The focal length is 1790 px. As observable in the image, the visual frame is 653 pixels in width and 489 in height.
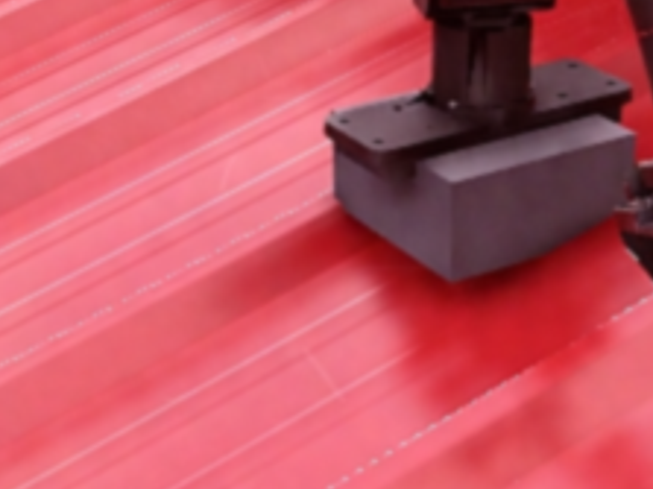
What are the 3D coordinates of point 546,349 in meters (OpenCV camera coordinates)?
(0.128, 0.062, 1.043)

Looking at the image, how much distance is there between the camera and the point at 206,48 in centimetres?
149.8

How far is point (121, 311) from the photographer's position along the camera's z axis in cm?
114.6

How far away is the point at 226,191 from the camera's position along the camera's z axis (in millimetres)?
1291

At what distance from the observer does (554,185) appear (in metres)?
1.109

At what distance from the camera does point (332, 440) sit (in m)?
1.021

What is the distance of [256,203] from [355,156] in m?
0.166

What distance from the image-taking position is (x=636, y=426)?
0.973 metres

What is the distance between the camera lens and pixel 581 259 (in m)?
1.110

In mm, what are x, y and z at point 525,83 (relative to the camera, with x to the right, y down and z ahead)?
(125, -101, 1123)

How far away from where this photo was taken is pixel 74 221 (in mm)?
1304

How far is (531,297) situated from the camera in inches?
42.87

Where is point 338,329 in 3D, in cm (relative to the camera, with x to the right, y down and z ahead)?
(0.7, 5.3, 111.2)

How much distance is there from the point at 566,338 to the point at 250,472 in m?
0.201
